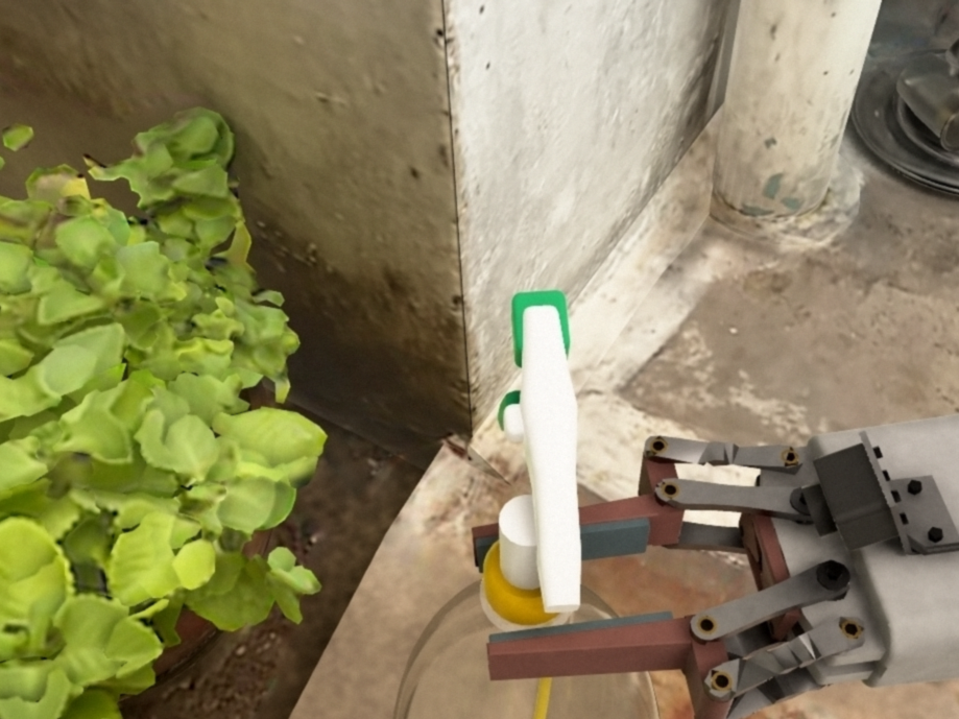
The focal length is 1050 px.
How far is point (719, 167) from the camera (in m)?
0.97
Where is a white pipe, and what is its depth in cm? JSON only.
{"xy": [791, 120], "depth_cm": 87.1}
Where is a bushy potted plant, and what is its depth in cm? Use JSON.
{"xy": [167, 365], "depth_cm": 54.6}
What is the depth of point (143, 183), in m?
0.63
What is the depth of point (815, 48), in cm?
81.3
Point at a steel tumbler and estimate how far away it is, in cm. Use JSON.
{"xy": [934, 84], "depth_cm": 103.3}
